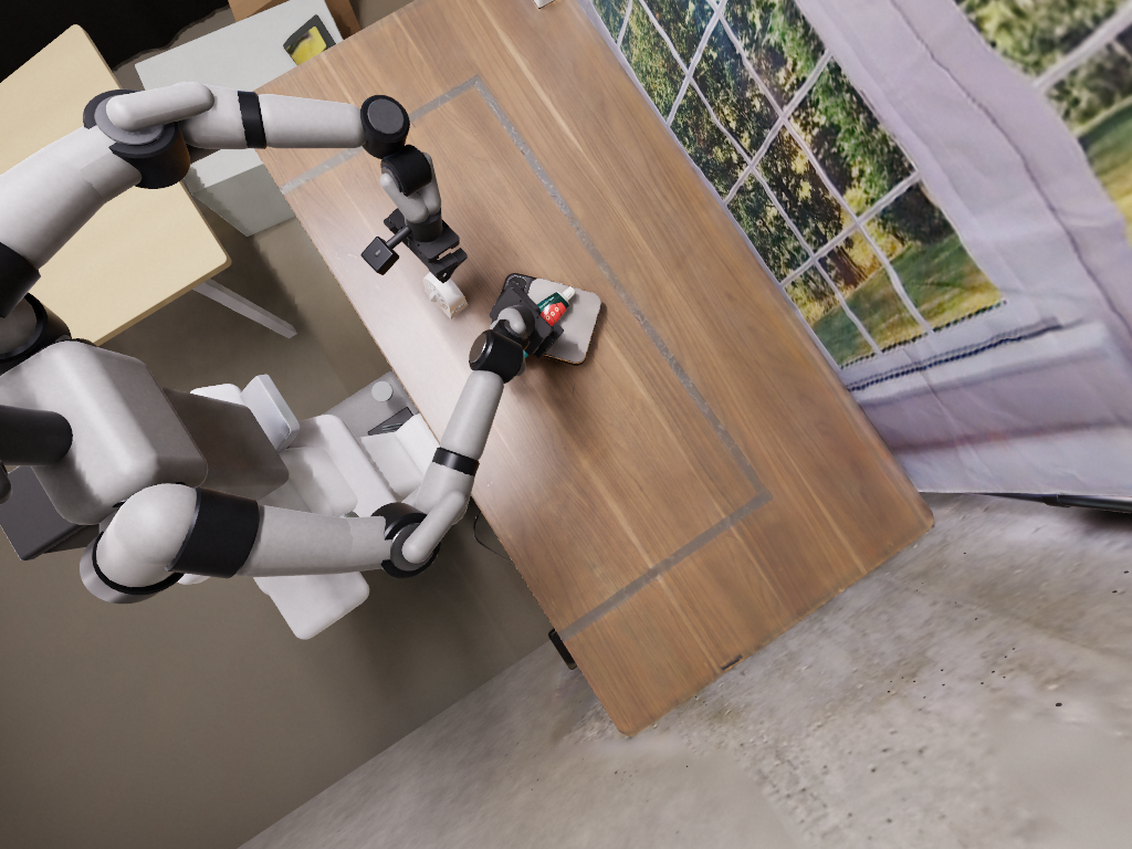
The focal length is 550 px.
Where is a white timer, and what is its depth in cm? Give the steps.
Position in the image: (452, 296)
Edges: (427, 274), (459, 312)
Span in the image = √((459 − 427)² + (312 − 274)²) = 50 px
True span ≈ 9.8 cm
Distance = focal length × true span / span in the image = 550 × 9.8 / 50 = 107.8 cm
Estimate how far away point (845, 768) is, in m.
0.690
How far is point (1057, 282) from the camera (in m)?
0.640
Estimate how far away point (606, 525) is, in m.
1.075
